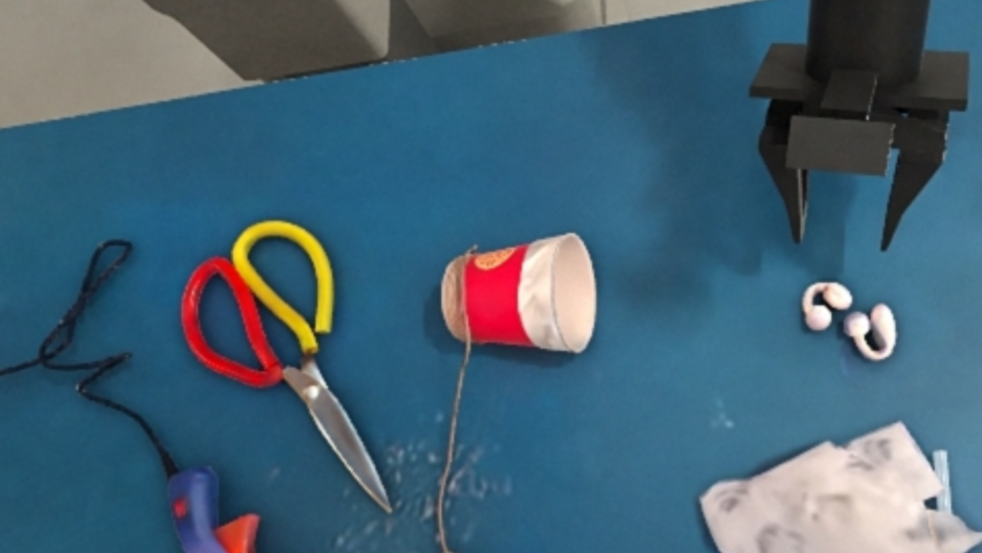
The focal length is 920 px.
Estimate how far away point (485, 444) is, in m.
0.598
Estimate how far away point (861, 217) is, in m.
0.582
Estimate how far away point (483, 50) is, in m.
0.678
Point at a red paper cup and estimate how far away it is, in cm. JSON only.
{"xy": [518, 279], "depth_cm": 55.1}
